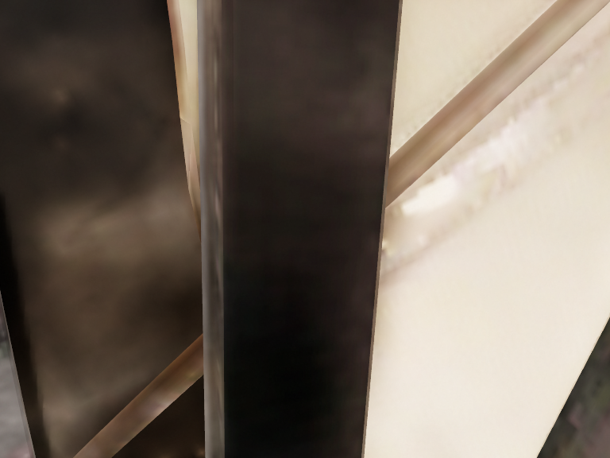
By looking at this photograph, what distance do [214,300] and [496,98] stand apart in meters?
0.049

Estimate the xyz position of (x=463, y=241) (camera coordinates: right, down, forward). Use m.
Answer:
(0.030, 0.002, 0.101)

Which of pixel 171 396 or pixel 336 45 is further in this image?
pixel 171 396

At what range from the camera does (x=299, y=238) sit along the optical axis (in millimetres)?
66

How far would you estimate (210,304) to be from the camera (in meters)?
0.076

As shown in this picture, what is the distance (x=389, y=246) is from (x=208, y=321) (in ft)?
0.119

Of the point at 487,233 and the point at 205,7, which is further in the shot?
the point at 487,233

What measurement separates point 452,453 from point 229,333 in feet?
0.243

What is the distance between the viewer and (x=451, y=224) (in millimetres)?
99

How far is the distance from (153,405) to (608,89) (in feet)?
0.326

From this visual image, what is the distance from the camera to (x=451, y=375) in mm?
110

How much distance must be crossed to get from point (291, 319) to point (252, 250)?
1.1cm

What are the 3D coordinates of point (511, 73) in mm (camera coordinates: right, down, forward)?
(29, -22, 76)

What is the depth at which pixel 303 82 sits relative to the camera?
6.0 cm

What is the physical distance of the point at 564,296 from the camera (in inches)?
4.37

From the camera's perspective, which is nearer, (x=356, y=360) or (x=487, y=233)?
(x=356, y=360)

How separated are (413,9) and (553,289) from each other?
63 millimetres

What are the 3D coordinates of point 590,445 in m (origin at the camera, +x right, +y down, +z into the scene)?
(0.059, 0.045, 0.112)

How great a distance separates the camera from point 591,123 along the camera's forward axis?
100mm

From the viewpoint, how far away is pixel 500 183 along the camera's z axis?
9.9 centimetres

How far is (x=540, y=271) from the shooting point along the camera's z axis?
0.107 meters
